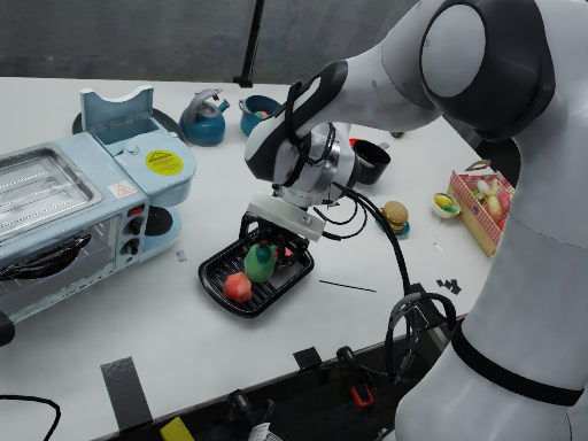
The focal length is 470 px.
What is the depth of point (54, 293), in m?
0.759
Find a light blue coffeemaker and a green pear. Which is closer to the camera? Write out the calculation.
Light blue coffeemaker: at (80, 257), depth: about 74.8 cm
Green pear: at (260, 267), depth: about 91.0 cm
Comparison: 74.8 < 91.0
Answer: light blue coffeemaker
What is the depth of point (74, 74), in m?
1.517
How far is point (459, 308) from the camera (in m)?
1.115
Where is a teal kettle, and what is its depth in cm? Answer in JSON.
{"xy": [203, 129], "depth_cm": 117.9}
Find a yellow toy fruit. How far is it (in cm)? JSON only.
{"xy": [445, 203], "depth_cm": 130.7}
